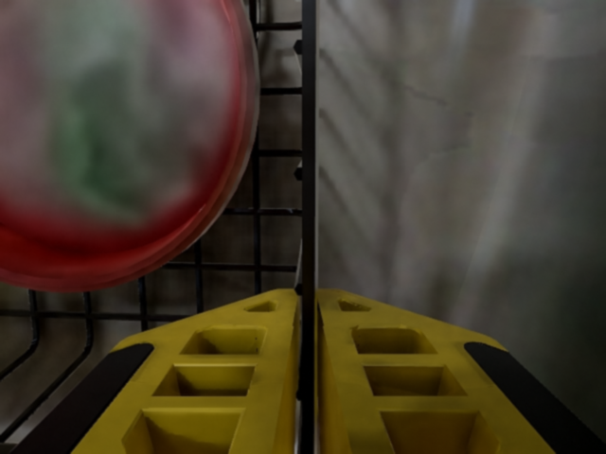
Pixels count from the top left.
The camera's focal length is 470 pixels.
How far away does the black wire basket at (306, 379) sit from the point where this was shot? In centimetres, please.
Approximately 8.3 cm.
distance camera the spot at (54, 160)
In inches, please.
Approximately 5.8 in.
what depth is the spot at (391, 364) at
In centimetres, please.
Approximately 6.2 cm.
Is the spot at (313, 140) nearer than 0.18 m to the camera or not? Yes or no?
Yes.
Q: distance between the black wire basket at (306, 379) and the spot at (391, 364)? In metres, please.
Approximately 0.025 m.
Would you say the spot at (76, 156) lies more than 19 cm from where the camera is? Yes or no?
No.
